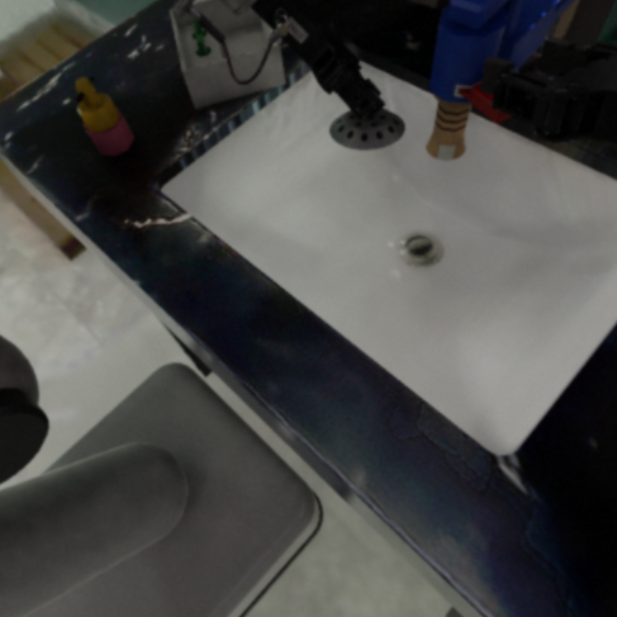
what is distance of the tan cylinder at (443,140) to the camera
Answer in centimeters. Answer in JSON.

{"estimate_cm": 41.9}

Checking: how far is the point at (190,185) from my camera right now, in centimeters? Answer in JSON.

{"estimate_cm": 54.3}

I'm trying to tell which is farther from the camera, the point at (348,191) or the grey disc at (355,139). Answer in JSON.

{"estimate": "point at (348,191)"}

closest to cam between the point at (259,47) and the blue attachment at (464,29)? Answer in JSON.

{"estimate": "blue attachment at (464,29)"}

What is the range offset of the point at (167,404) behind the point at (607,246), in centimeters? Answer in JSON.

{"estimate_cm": 47.6}

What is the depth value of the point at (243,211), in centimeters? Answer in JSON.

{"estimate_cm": 59.5}

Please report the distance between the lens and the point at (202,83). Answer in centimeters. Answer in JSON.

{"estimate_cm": 52.8}

